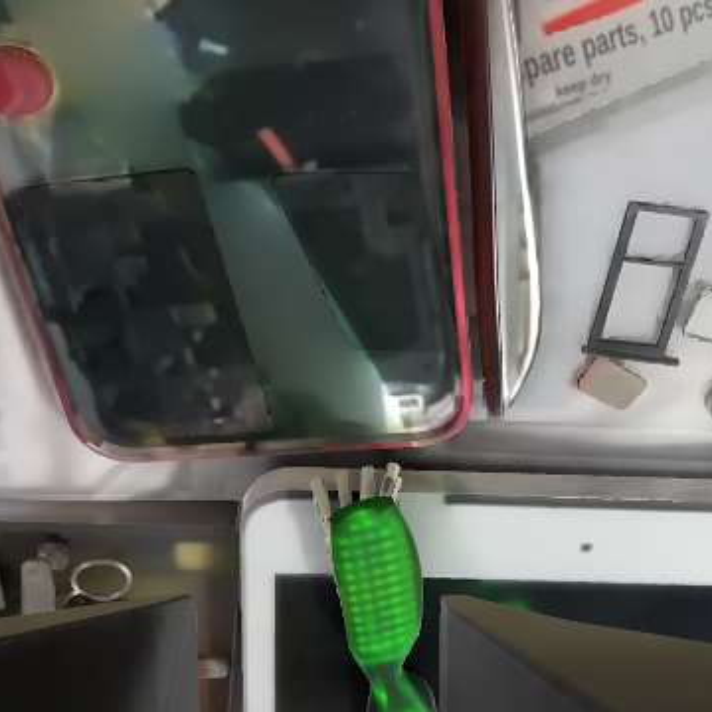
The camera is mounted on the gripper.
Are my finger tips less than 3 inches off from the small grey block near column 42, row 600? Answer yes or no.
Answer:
No
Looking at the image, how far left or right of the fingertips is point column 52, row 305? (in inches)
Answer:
Left 2.2 inches
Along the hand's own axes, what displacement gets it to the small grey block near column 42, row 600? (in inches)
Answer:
Left 2.5 inches, down 1.6 inches, forward 4.0 inches
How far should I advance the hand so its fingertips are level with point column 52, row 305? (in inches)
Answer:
About 3.6 inches
